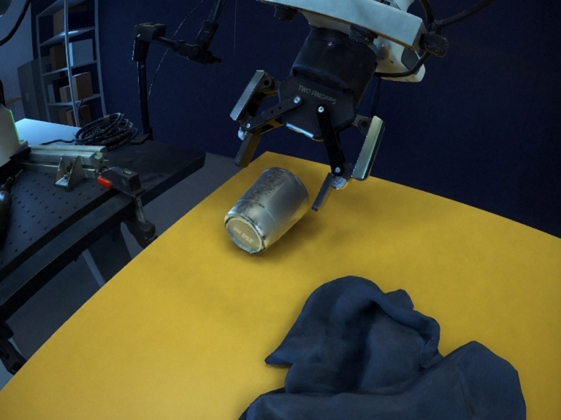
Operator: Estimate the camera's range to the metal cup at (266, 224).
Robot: 0.240 meters
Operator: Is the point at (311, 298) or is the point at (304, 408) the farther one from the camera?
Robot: the point at (311, 298)
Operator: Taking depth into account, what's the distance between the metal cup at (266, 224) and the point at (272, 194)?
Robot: 0.031 meters
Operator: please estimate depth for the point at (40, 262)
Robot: 0.225 meters
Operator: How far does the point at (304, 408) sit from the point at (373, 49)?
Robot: 0.290 meters
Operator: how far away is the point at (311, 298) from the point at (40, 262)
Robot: 0.300 meters
